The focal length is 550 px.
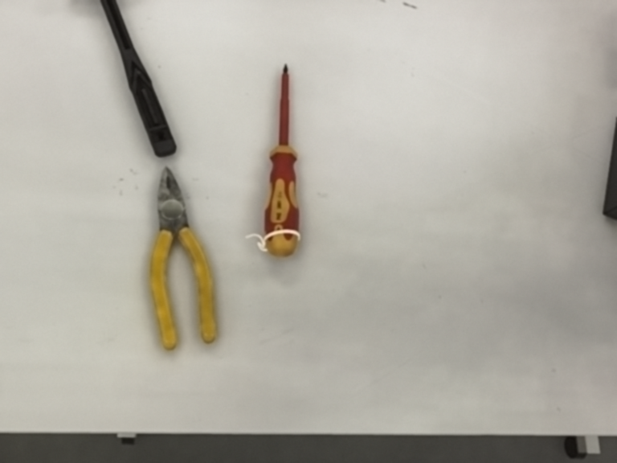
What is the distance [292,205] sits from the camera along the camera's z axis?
0.478m

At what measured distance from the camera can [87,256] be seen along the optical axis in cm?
45.8

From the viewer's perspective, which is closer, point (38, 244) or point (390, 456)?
point (38, 244)

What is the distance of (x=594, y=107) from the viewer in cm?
62.4

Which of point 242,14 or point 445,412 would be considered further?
point 242,14

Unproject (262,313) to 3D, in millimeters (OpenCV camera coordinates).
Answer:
(-40, 71, 470)

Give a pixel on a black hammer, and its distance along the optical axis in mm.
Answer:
(149,117), 497 mm

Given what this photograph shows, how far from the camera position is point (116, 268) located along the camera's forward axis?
1.507ft

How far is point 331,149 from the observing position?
1.765 ft

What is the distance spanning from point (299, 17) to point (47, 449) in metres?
0.945

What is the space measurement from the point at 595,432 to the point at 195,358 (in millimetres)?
361

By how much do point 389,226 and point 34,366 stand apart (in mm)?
324

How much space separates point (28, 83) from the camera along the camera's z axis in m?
0.501

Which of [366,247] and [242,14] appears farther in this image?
[242,14]

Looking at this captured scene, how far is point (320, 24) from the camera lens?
1.931ft

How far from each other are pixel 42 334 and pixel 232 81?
0.948 feet

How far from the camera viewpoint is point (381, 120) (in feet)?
1.841

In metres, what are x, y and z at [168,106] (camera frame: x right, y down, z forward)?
(-0.133, -0.119, 0.520)
